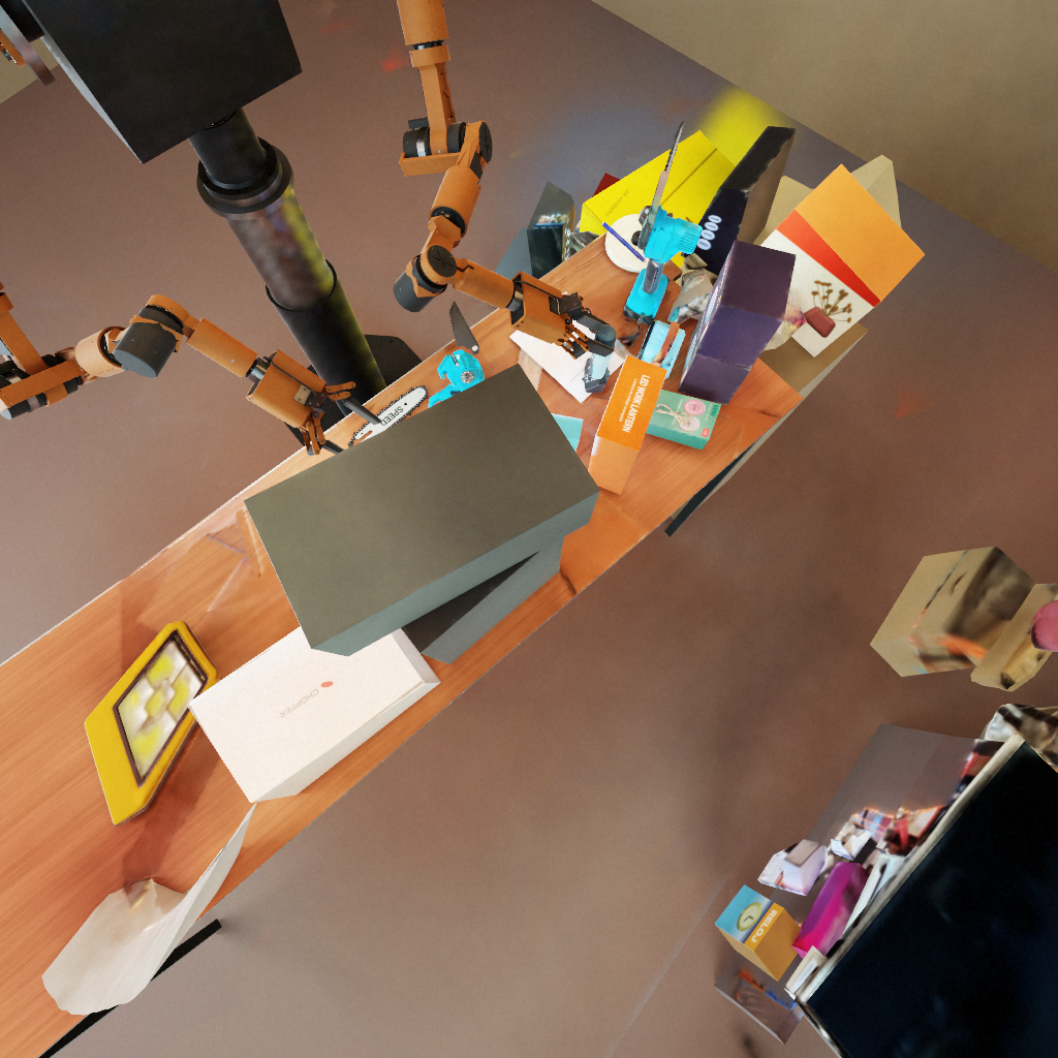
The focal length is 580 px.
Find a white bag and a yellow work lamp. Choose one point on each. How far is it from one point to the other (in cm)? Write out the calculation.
White bag: pixel (97, 979), depth ≈ 81.7 cm
Yellow work lamp: pixel (162, 686), depth ≈ 99.6 cm
Offset across the image ≈ 36.7 cm
Depth offset = 99.6 − 81.7 = 17.9 cm
Distance = √(offset across the image² + depth offset²) = √(36.7² + 17.9²) = 40.8 cm
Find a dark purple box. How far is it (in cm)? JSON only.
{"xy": [758, 289], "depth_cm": 94.7}
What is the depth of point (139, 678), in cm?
99.8
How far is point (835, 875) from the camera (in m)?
1.429
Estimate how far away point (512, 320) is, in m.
0.883
